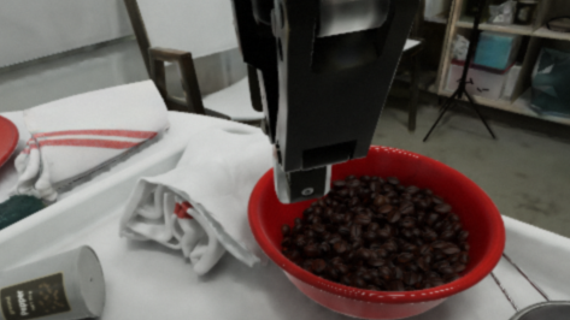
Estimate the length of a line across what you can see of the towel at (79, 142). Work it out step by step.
Physical size ≈ 15.8 cm
Opposite edges: (14, 161), (167, 118)
Size in the image = √((167 - 14)² + (161 - 118)²) = 159 px
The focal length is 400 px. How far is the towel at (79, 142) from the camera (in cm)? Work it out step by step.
Depth = focal length · physical size / size in the image = 400 · 15.8 / 159 = 39.7 cm
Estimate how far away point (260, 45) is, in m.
0.113
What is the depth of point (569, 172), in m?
1.688
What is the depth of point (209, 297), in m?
0.275
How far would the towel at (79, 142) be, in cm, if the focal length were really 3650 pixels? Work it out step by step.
Depth = focal length · physical size / size in the image = 3650 · 15.8 / 159 = 362.7 cm
